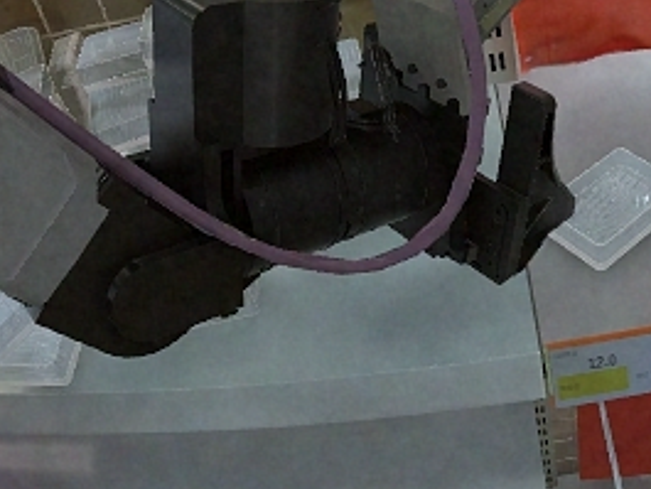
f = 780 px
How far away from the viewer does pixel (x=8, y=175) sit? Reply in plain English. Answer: It's roughly 23.5 centimeters from the lens.
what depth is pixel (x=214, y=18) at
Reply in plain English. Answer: Close to 26.4 centimeters.
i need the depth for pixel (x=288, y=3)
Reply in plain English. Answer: Looks like 26.8 centimeters.
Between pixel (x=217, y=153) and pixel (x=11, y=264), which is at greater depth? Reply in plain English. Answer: Pixel (x=217, y=153) is more distant.
